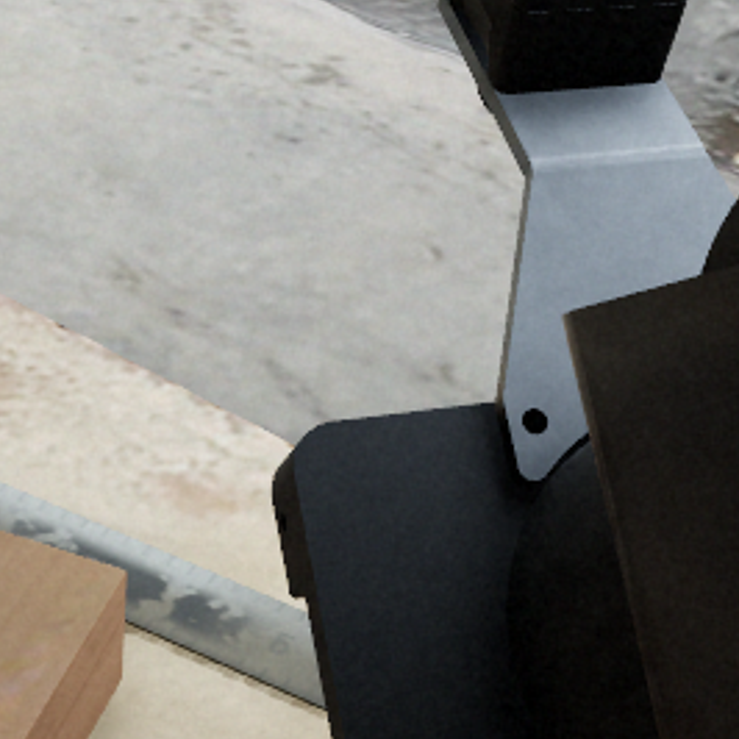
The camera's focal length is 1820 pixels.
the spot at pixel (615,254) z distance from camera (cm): 23.9
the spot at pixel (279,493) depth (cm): 22.9
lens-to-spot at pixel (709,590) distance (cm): 15.3
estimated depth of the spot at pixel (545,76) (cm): 24.8
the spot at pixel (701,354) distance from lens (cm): 15.1
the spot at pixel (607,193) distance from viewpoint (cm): 24.1
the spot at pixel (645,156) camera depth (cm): 24.4
